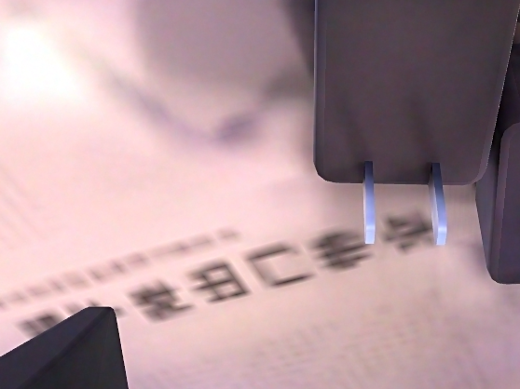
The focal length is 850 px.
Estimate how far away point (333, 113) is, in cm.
15.3
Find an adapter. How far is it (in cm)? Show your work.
Position in the image: (383, 60)
Endpoints: (313, 120), (495, 122)
Size in the image = sqrt((495 - 313)^2 + (122 - 120)^2) = 182 px
Actual size ≈ 3.3 cm
Depth = focal length * actual size / size in the image = 850 * 3.3 / 182 = 15.4 cm
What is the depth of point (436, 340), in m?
0.24
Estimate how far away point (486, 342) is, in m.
0.25
